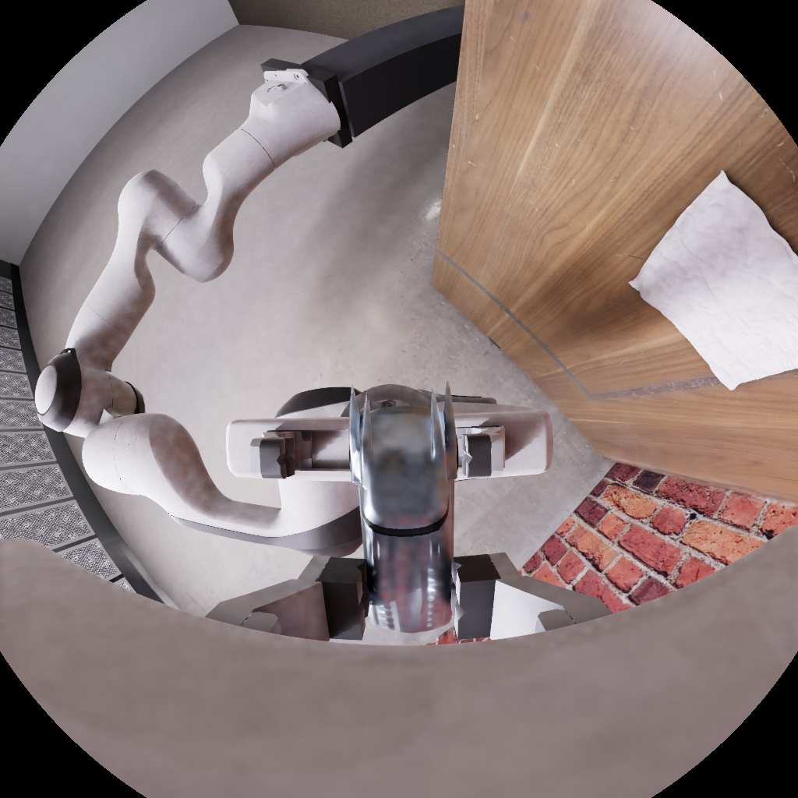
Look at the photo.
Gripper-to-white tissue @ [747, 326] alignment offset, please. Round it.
Move 34 cm right and 13 cm up to align with the white tissue.
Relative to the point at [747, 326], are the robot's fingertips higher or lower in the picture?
The robot's fingertips are lower in the picture.
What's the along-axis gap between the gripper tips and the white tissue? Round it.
Roughly 11 cm ahead of the tips.
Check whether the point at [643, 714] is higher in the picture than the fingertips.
No.
